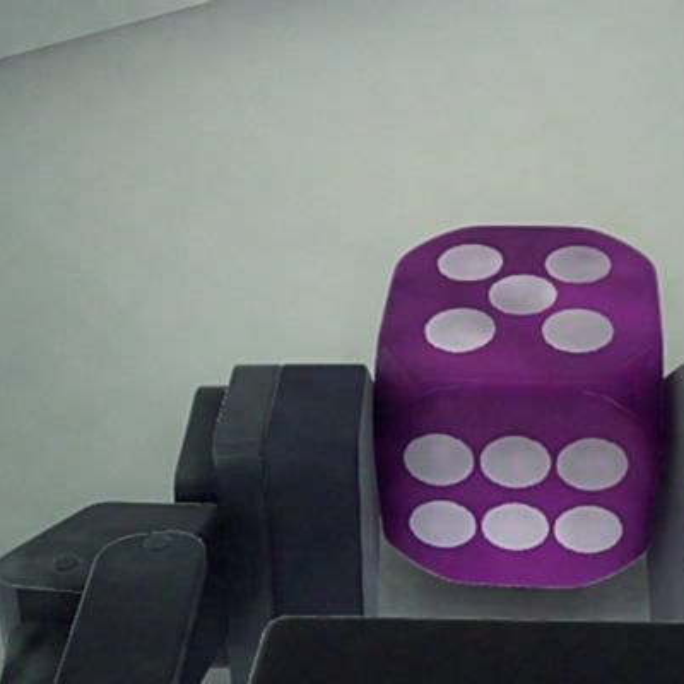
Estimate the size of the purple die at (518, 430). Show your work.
True size ≈ 4.9 cm
Endpoints: (518, 225), (518, 586)
Apparent size = 586 − 225 = 361 px
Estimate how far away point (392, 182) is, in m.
0.234
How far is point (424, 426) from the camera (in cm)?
13.0
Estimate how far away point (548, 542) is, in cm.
14.1
